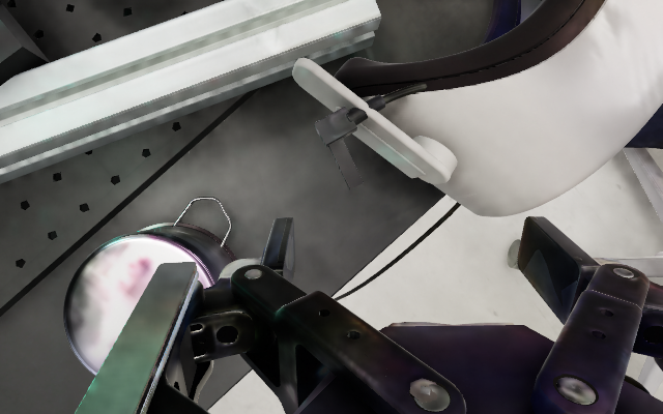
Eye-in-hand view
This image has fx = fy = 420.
Gripper tips nearest to the spot at <106, 194> or the spot at <649, 90>?
spot at <649, 90>
Advance the TCP 70 mm along its approach direction: would it remain short of the spot at <19, 174>? True or false?
true
Which way, and how far, should the hand shift sideways to be centered on the spot at <19, 174> in mm?
left: 219
